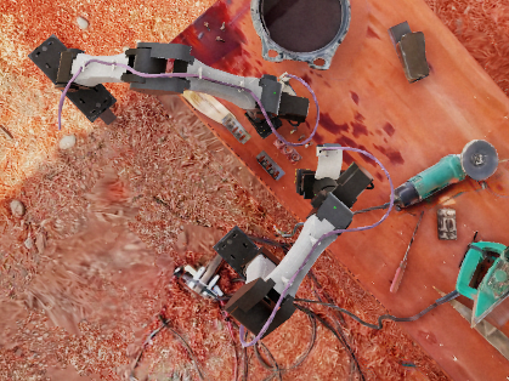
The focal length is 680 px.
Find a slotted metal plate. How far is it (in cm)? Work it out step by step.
Pixel: (264, 154)
Endpoints: (259, 154), (280, 176)
Size in pixels = √((280 - 259)² + (176 - 154)²) = 30 px
Real size ≈ 7.7 cm
Depth = focal length · real size / size in pixels = 680 · 7.7 / 30 = 174.5 cm
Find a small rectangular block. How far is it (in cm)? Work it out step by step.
Pixel: (444, 233)
Endpoints: (445, 208), (447, 240)
Size in pixels = √((447 - 445)² + (240 - 208)²) = 32 px
Real size ≈ 8.2 cm
Depth = focal length · real size / size in pixels = 680 · 8.2 / 32 = 174.2 cm
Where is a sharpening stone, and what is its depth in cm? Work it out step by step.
Pixel: (416, 49)
Endpoints: (407, 34), (421, 76)
Size in pixels = √((421 - 407)² + (76 - 34)²) = 44 px
Real size ≈ 11.3 cm
Depth = focal length · real size / size in pixels = 680 · 11.3 / 44 = 174.6 cm
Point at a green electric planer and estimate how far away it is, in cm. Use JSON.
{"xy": [503, 285], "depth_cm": 164.4}
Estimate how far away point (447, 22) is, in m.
2.378
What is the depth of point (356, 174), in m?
1.380
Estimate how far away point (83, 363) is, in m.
2.330
